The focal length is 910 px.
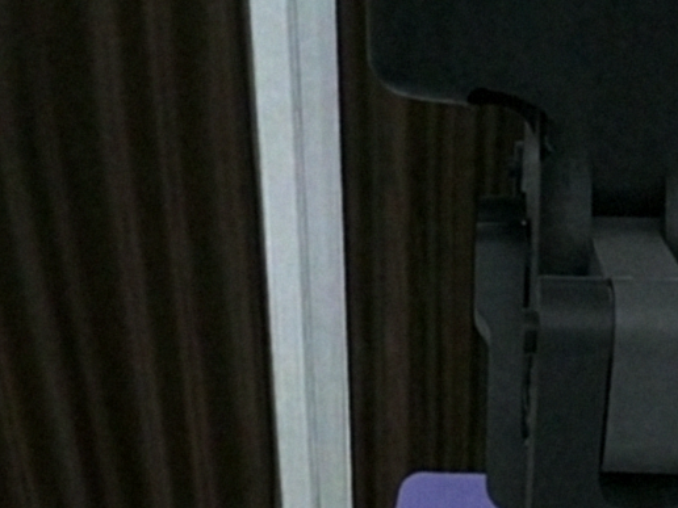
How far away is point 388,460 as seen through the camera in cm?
76.3

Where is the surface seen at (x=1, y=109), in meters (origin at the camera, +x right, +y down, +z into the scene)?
(-0.180, -0.074, 0.544)

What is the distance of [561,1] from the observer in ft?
0.370

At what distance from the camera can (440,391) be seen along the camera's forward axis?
0.854m

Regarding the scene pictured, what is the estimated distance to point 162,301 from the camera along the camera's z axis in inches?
24.00

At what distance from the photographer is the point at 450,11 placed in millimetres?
122

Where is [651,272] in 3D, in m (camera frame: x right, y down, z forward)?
(0.035, 0.002, 0.100)

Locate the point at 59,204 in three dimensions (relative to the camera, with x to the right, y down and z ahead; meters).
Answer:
(-0.158, -0.025, 0.565)

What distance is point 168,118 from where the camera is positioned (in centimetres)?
59.3

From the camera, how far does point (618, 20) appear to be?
111 mm

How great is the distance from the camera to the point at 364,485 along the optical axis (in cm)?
72.4

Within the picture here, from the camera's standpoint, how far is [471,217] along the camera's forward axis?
87.3cm
